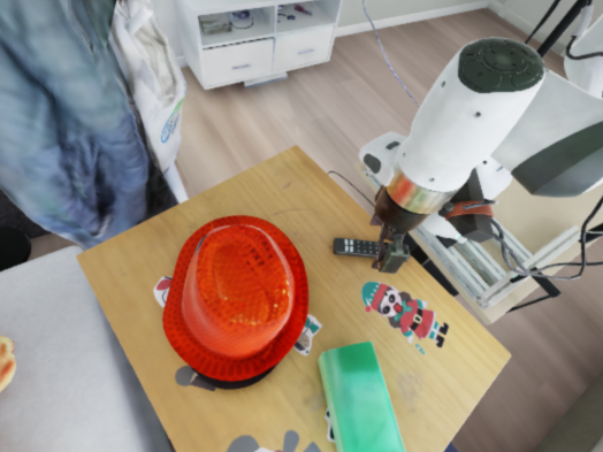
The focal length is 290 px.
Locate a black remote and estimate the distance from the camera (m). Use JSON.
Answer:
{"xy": [353, 247], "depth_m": 0.568}

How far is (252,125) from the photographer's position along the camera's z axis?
6.807 ft

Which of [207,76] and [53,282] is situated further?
[207,76]

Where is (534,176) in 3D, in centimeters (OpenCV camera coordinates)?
(24.2, -5.1, 31.2)

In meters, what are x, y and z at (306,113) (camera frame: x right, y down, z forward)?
(0.038, -0.850, 2.225)

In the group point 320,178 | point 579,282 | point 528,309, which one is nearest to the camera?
point 320,178

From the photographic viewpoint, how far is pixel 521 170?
1.056ft

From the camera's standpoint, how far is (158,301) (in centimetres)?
48.3

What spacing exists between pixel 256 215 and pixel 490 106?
0.43 meters

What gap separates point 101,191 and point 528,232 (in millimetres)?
1171

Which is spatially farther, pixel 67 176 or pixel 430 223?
pixel 430 223

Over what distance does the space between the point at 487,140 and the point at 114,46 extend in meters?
0.59

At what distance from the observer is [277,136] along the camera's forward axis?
2.06 meters

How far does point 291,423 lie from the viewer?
1.392 ft

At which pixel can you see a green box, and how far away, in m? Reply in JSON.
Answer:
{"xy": [365, 397], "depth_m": 0.379}

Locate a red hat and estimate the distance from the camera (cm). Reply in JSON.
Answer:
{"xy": [245, 327], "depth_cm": 34.9}

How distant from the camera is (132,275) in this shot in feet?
1.64

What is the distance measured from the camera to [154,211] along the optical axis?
0.74 m

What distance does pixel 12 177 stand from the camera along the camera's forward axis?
1.527 feet

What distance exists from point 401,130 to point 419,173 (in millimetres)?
2149
